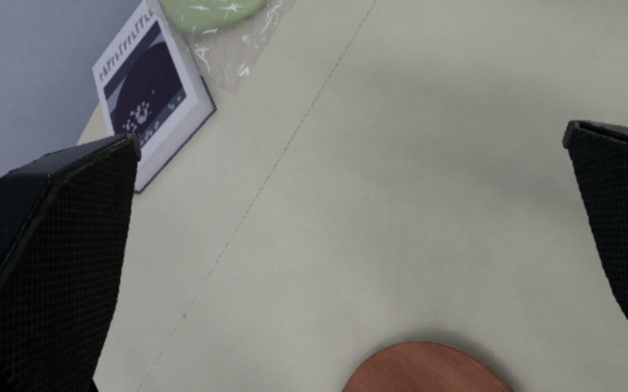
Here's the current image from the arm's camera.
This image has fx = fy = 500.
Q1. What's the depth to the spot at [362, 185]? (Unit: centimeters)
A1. 41.3 centimeters

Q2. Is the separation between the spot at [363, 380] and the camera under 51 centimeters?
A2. yes

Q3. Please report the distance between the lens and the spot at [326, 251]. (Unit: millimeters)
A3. 418 millimeters

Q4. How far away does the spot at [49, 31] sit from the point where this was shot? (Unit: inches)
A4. 29.1 inches

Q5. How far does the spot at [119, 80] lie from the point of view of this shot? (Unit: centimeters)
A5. 66.7 centimeters

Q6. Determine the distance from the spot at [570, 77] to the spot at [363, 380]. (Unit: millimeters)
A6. 250 millimeters

